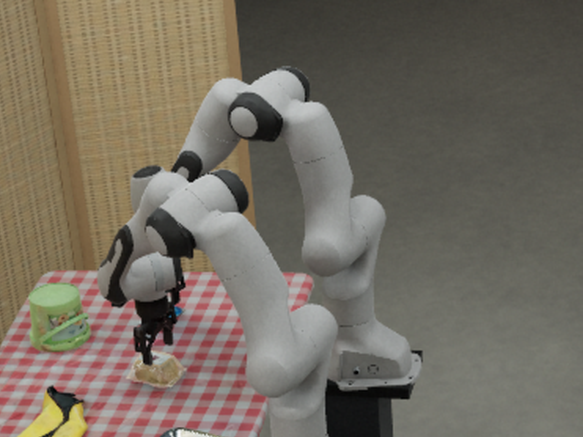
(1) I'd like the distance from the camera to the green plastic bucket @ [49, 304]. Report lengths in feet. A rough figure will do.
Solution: It's roughly 15 feet from the lens.
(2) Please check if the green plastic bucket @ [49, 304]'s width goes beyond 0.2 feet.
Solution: yes
